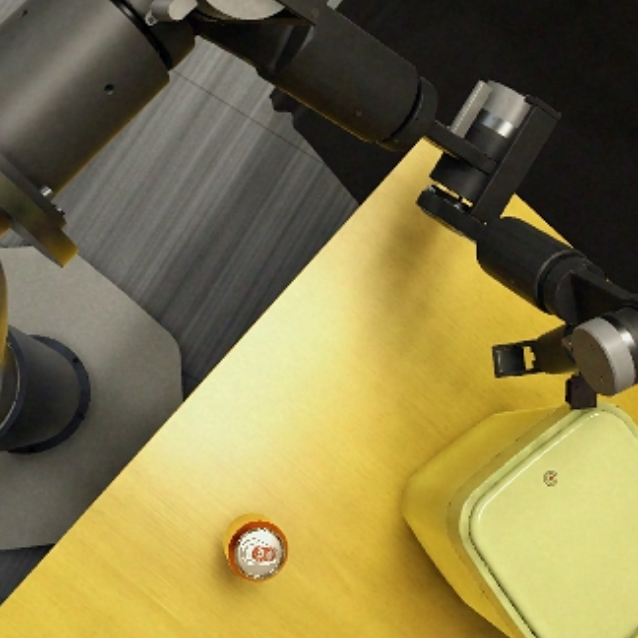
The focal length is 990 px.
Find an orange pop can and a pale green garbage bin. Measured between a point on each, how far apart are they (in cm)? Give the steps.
Orange pop can: pixel (264, 552), depth ≈ 105.7 cm
Pale green garbage bin: pixel (509, 536), depth ≈ 93.7 cm
Difference across the image ≈ 25.4 cm
Depth difference = 105.7 - 93.7 = 12.0 cm
Straight-line distance = √(difference across the image² + depth difference²) = √(25.4² + 12.0²) = 28.1 cm
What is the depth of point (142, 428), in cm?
183.6
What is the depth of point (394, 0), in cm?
166.9
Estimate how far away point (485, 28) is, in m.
1.56
